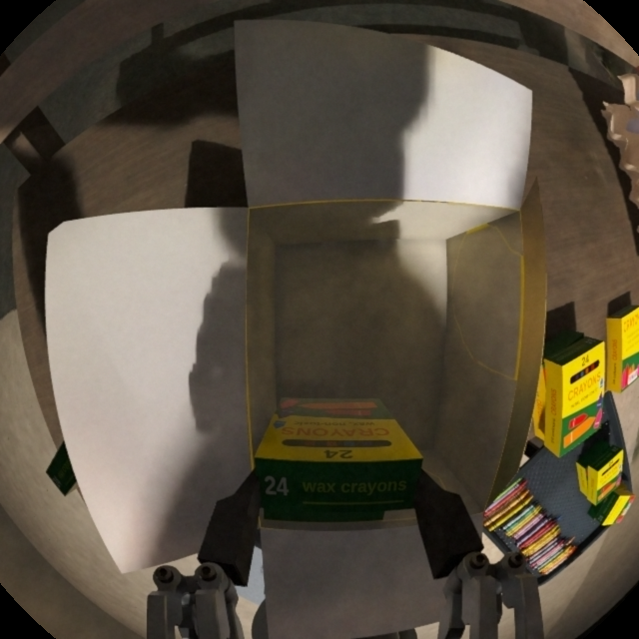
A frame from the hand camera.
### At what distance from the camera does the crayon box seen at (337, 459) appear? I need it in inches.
4.1 in.

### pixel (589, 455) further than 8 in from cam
Yes.

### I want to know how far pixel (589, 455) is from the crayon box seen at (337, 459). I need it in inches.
20.7 in.

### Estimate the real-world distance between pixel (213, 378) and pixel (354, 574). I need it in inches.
5.6 in.

